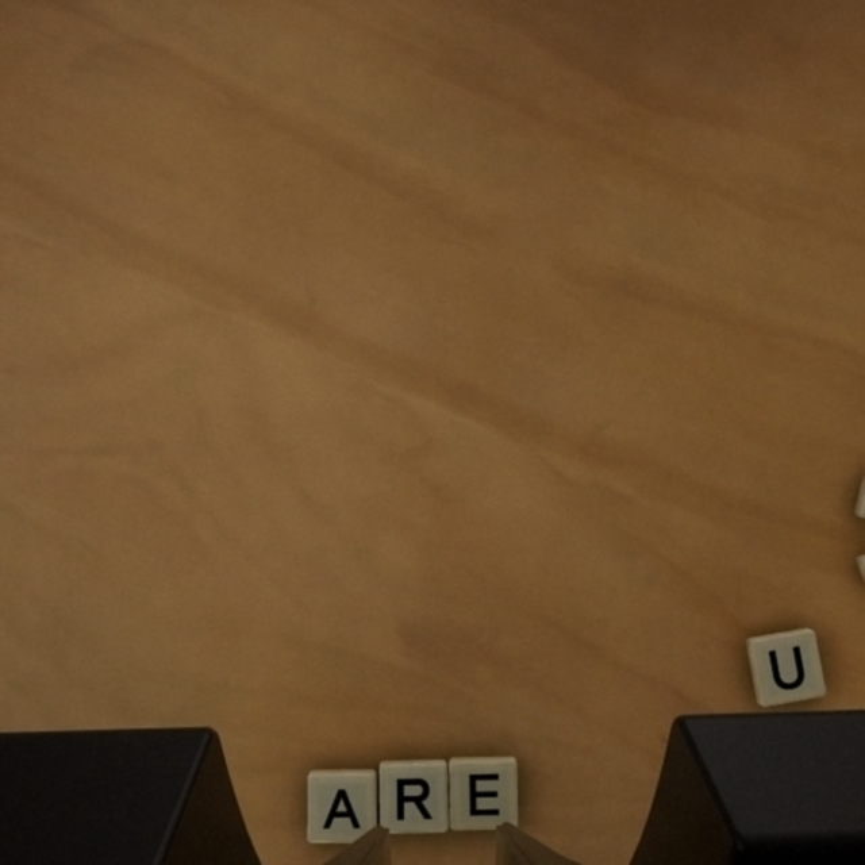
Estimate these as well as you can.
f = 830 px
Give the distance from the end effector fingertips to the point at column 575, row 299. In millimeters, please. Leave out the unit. 150
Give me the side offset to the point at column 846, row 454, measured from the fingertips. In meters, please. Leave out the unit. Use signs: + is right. 0.119
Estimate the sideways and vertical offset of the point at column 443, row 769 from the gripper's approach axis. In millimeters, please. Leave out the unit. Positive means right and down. (2, 48)
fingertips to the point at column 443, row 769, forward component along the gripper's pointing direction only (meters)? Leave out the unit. 0.063
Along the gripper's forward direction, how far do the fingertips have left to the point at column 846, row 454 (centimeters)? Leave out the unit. 10.7
